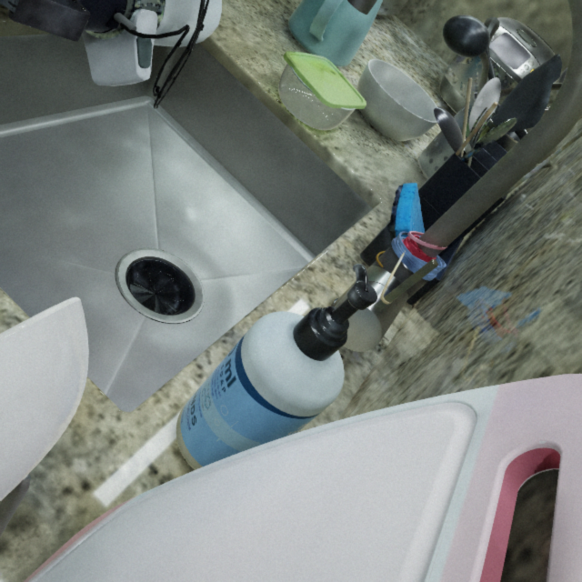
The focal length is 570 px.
[request] Tell me how far into the scene the spot at pixel x=508, y=340 sits, measured from the camera. Measure in meters. Use a full sentence.
[reply] The spot at pixel x=508, y=340 lies at roughly 0.278m from the camera.
[request] Where along the depth axis is the spot at pixel x=24, y=336, counting from the camera, in meters? Use a full sentence.
[reply] The camera sees the spot at pixel x=24, y=336 at a depth of 0.156m.
[request] Give an estimate of the distance between the gooseneck tap at x=436, y=235 and the spot at pixel x=99, y=189. Measure in meters. Use a full sentence.
[reply] Measured point to point, the gooseneck tap at x=436, y=235 and the spot at pixel x=99, y=189 are 0.450m apart.
[request] Which is nearer in depth, the black utensil at x=530, y=111 or the grey bowl at x=387, y=109? Use a full sentence.
[reply] Looking at the black utensil at x=530, y=111 and the grey bowl at x=387, y=109, the camera sits closer to the black utensil.
[request] How far does the black utensil at x=530, y=111 sit from the grey bowl at x=387, y=109, in meters? Use a full sentence.
[reply] The Euclidean distance from the grey bowl at x=387, y=109 to the black utensil at x=530, y=111 measures 0.218m.
